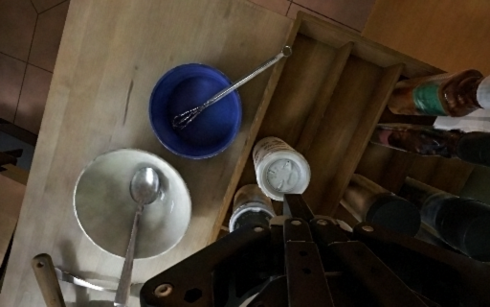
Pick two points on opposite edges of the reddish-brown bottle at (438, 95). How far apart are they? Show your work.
Actual size: about 4.3 cm
Opposite edges: (435, 74), (442, 116)
Size in the image = sqrt((442 - 435)^2 + (116 - 74)^2) = 43 px
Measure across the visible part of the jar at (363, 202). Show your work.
Actual size: about 4.6 cm
Opposite edges: (355, 217), (375, 183)
Size in the image = sqrt((375 - 355)^2 + (217 - 183)^2) = 39 px
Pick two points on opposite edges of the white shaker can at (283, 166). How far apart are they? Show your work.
Actual size: about 4.7 cm
Opposite edges: (255, 172), (307, 162)
Size in the image = sqrt((307 - 255)^2 + (172 - 162)^2) = 53 px
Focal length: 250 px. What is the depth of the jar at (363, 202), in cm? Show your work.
Distance from the camera = focal length * actual size / size in the image = 250 * 4.6 / 39 = 29.5 cm
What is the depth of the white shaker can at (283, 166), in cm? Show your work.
Distance from the camera = focal length * actual size / size in the image = 250 * 4.7 / 53 = 22.2 cm
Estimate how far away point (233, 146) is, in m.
0.340
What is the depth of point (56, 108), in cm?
33.0
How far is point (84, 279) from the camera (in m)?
0.376
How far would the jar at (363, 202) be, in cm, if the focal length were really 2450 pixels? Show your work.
Distance from the camera = focal length * actual size / size in the image = 2450 * 4.6 / 39 = 289.0 cm
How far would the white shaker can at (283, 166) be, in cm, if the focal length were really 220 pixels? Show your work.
Distance from the camera = focal length * actual size / size in the image = 220 * 4.7 / 53 = 19.5 cm
